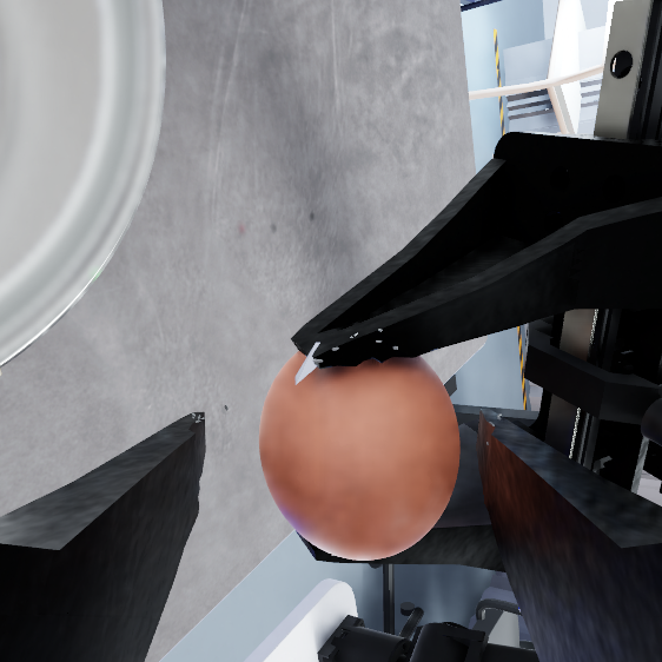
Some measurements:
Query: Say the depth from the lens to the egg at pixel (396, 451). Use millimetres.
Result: Approx. 103 mm.
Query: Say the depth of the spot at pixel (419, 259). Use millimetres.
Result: Approx. 136 mm.
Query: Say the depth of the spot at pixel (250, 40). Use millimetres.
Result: Approx. 442 mm.
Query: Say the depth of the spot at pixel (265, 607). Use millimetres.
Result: Approx. 1659 mm.
